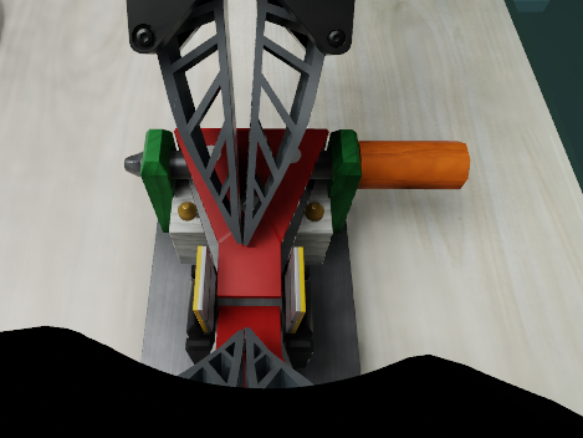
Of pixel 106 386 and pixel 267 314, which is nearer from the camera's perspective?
pixel 106 386

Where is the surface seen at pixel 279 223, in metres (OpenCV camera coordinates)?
(-0.004, 0.001, 0.155)

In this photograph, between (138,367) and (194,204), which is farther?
(194,204)

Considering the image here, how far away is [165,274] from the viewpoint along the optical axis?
195 millimetres

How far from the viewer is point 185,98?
133mm

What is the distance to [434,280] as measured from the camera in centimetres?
21.5

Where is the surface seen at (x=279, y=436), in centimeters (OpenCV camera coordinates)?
(0.0, 0.7, 1.6)

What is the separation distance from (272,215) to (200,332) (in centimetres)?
4.5

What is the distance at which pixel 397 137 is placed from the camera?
0.250 m

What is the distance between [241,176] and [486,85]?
17.7 centimetres

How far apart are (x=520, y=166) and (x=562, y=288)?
0.209 feet

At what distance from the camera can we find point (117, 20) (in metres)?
0.278

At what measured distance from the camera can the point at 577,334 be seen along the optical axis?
0.209 metres

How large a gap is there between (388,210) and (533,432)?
8.53 inches

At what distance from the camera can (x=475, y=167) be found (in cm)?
24.5

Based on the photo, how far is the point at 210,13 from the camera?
4.75 inches

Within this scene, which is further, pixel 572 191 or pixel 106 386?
pixel 572 191

